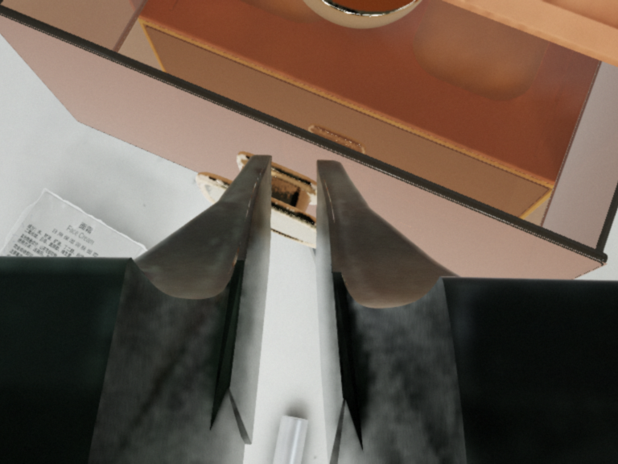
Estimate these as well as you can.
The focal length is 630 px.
the spot at <91, 162> camera depth	0.376m.
farther of the spot at <193, 461> and the spot at <607, 60>	The spot at <607, 60>.
Distance (the spot at <314, 359>, the spot at <607, 60>)	0.238m.
farther from camera (the spot at <238, 400> vs the spot at <314, 359>)	The spot at <314, 359>.
distance camera to the spot at <356, 401>	0.074m.
